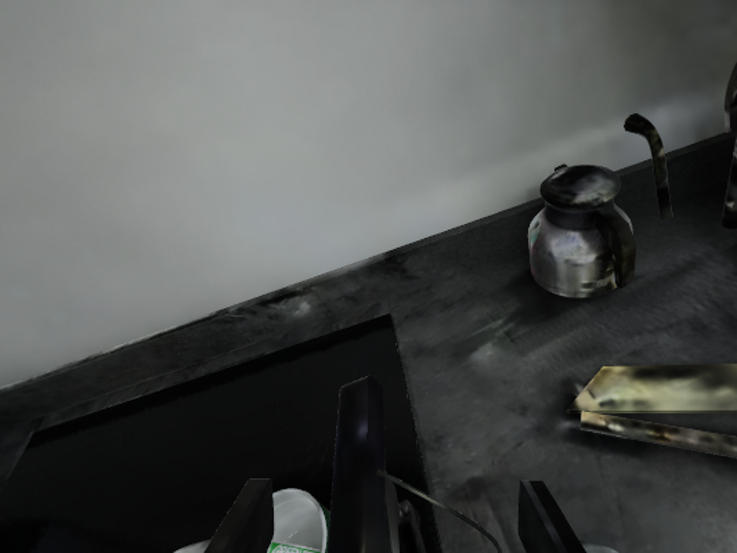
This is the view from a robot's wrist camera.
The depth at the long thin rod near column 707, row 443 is 43 centimetres.
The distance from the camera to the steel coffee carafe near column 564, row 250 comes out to 60 centimetres.
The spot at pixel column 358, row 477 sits 31 centimetres from the camera.
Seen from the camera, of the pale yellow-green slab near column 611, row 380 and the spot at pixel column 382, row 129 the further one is the spot at pixel column 382, row 129.
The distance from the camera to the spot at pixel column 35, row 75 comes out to 53 centimetres.
